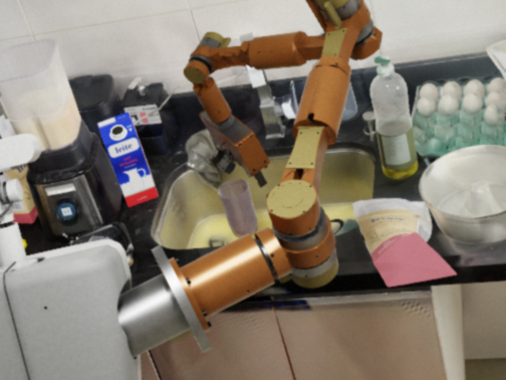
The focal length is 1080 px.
Operator: To grasp the clear bottle at [394, 157], what opening width is needed in centimeters? Use a full sentence.
Robot: The clear bottle at [394, 157] has a width of 7 centimetres.
Operator: How far from the camera would you say the flour bag at [399, 254] is in centimeters? Use a full sentence.
Robot: The flour bag at [399, 254] is at a depth of 193 centimetres.
Operator: Could you estimate how far the clear bottle at [394, 157] is from the camera in centimeters? Use a full sentence.
Robot: The camera sees the clear bottle at [394, 157] at a depth of 217 centimetres.
Operator: The clear blender jar at [24, 99] to the clear bottle at [394, 157], how far in centimeters? Use a full sentence.
Robot: The distance of the clear blender jar at [24, 99] from the clear bottle at [394, 157] is about 75 centimetres.
